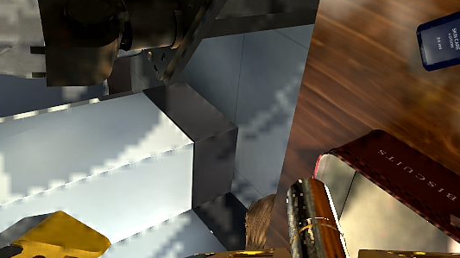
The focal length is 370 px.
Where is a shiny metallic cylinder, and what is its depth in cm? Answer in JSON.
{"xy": [318, 201], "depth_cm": 15.4}
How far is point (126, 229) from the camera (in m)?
1.698
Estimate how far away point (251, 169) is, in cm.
184.2
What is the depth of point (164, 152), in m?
1.589
